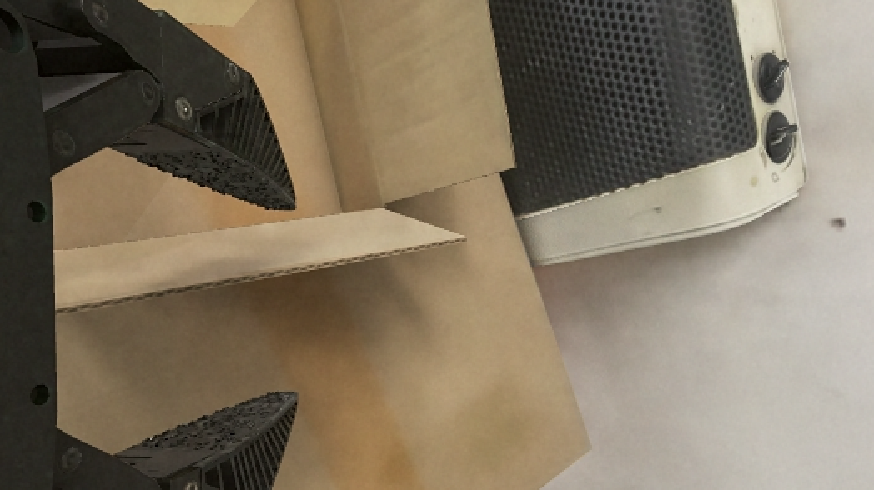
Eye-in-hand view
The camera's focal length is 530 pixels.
How far should the fingers shift up or down, in the wrist frame, to be in line with pixel (456, 140)? In m, please.
Answer:
up 0.086
whats the distance to pixel (799, 244) from the gripper fingers
In m, please. Number only.
Answer:
0.409
How do I reposition the tool tip sideways and up or down so it's aimed at pixel (499, 9)? In m, please.
Answer:
right 0.063, up 0.228
Does the end effector have to travel left to line up with pixel (456, 140)?
Answer:
No.
How far does pixel (456, 140) lie from the point of view of this shot? In m, please. Number only.
Answer:
0.282
